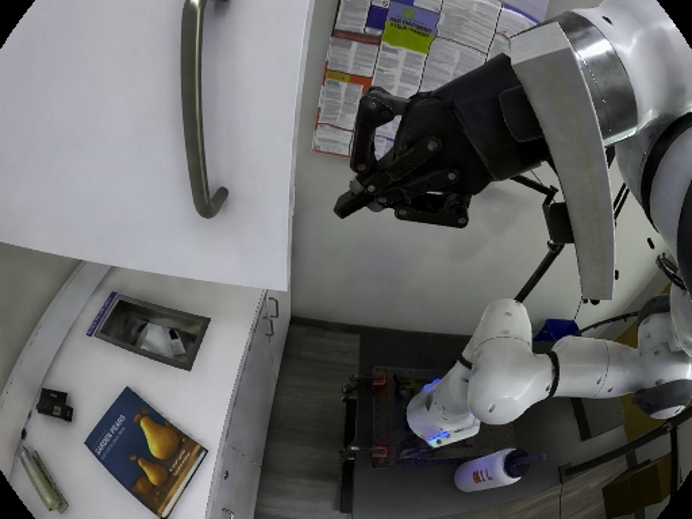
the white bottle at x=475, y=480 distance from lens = 18.2 in
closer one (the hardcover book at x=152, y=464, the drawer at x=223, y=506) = the hardcover book
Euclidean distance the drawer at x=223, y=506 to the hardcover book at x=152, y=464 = 8.8 in
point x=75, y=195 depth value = 5.1 in
